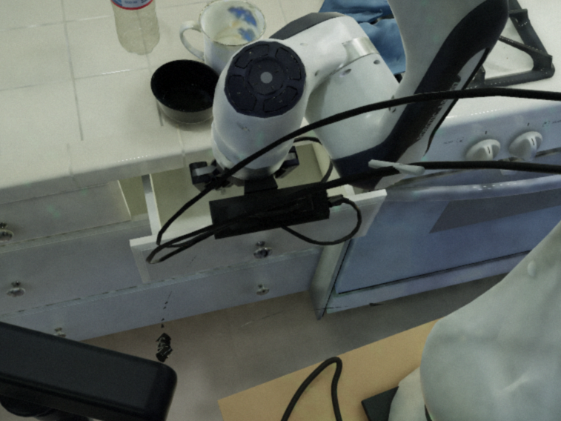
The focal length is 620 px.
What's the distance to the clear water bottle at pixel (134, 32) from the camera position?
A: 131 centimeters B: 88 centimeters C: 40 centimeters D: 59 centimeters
B

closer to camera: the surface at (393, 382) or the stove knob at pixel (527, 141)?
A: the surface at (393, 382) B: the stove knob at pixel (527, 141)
A

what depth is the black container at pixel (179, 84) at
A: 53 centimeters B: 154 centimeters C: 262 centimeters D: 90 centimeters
D

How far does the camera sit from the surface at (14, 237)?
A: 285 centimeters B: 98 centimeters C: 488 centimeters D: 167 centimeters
B

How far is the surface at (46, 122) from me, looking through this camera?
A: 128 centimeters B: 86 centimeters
B

